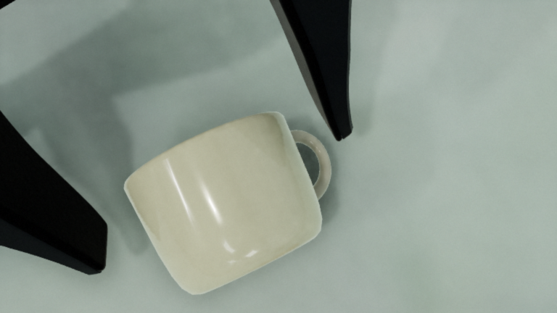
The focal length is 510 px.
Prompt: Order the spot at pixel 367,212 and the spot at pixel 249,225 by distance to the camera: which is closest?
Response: The spot at pixel 249,225.

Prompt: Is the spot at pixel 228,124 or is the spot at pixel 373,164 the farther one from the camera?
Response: The spot at pixel 373,164.

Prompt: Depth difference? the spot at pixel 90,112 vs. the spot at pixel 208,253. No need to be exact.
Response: 7 cm.

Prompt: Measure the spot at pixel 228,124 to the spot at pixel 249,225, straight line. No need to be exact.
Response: 3 cm.

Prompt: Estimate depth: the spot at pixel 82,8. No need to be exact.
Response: 22 cm.

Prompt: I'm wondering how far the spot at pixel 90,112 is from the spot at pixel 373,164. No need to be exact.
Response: 11 cm.

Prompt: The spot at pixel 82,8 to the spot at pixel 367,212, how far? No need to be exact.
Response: 15 cm.

